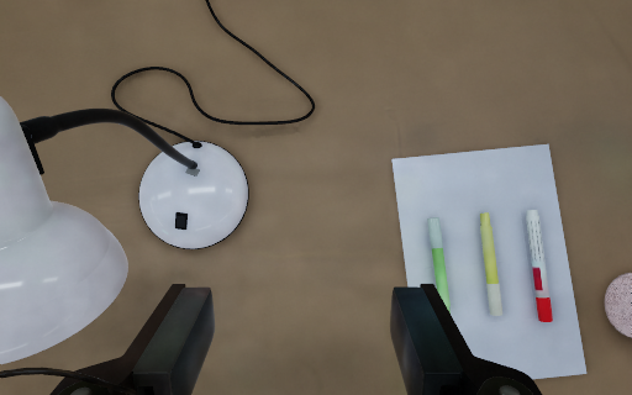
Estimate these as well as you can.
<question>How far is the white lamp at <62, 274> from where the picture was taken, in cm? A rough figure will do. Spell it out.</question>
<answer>twenty-one centimetres</answer>
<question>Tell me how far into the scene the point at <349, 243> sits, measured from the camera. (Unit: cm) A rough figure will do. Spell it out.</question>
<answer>fifty-three centimetres</answer>
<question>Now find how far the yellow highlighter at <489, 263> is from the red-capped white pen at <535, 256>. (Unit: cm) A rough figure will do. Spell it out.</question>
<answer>six centimetres</answer>
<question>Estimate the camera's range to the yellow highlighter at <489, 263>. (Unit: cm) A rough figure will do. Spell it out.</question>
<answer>fifty-one centimetres</answer>
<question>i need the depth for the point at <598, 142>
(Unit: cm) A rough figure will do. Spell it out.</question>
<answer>fifty-four centimetres</answer>
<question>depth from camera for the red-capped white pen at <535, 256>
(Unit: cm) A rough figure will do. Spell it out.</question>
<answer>fifty-one centimetres</answer>
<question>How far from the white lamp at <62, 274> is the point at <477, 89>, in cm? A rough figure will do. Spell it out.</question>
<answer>fifty-three centimetres</answer>
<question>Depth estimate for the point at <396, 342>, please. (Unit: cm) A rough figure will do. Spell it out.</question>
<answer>thirteen centimetres</answer>
